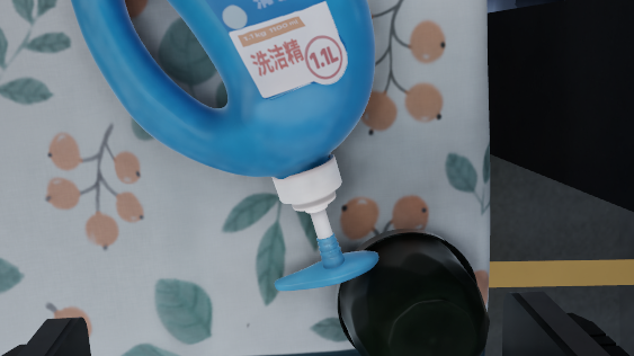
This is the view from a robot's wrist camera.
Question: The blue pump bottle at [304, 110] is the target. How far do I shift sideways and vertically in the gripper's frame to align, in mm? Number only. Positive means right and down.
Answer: [9, -28]

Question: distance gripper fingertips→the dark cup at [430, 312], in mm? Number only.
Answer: 217

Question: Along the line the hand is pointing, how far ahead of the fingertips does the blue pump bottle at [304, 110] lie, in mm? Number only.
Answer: 196

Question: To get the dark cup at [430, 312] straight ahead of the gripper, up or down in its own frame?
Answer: down

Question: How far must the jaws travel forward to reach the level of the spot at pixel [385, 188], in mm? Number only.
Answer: 261

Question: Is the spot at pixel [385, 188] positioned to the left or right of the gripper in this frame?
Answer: right

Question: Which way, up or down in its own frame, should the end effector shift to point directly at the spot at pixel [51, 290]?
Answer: down

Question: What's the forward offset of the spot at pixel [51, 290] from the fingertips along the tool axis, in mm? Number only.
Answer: 253

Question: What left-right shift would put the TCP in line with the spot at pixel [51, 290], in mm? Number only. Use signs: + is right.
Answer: -137

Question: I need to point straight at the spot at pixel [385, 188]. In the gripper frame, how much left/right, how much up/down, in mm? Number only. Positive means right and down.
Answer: [59, 24]

